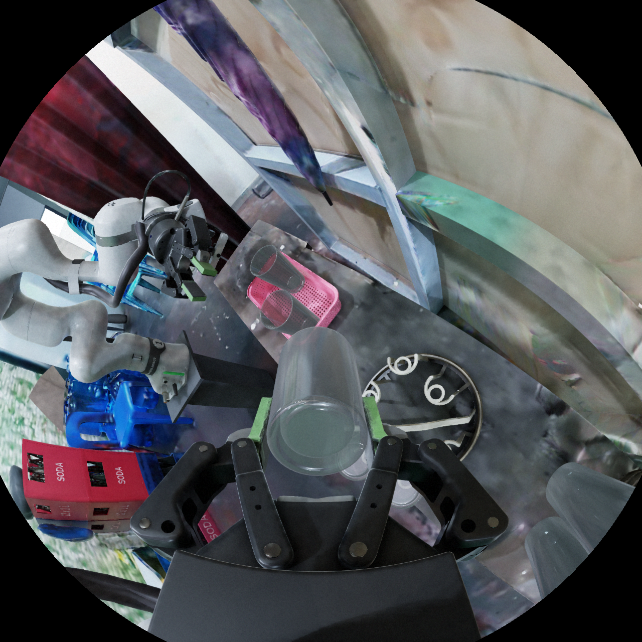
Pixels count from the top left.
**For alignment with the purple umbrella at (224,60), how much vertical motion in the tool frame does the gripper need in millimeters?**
up by 342 millimetres

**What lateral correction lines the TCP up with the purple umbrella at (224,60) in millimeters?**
left by 108 millimetres

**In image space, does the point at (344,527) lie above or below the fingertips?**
below

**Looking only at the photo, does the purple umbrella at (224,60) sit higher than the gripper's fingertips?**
yes

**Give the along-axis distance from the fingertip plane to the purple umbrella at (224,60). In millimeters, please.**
approx. 103 millimetres

